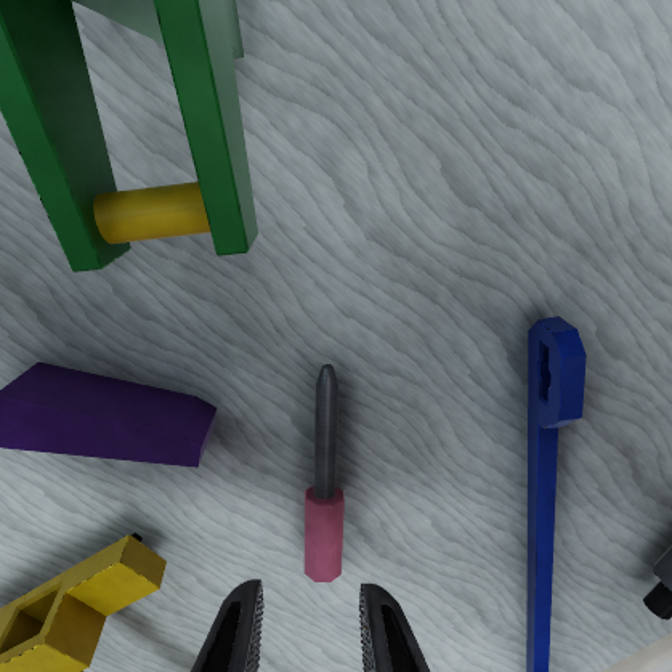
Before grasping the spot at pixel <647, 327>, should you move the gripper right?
yes
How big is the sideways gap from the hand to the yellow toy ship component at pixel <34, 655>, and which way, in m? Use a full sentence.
To be in line with the yellow toy ship component, the fingertips should slide 0.084 m to the left.
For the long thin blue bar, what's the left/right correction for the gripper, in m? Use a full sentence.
The lateral offset of the long thin blue bar from the gripper fingertips is 0.063 m to the right.
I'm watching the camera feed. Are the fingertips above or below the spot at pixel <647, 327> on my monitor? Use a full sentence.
In the shot, the fingertips are below the spot at pixel <647, 327>.
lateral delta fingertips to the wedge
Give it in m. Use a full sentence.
To be in line with the wedge, the fingertips should slide 0.047 m to the left.
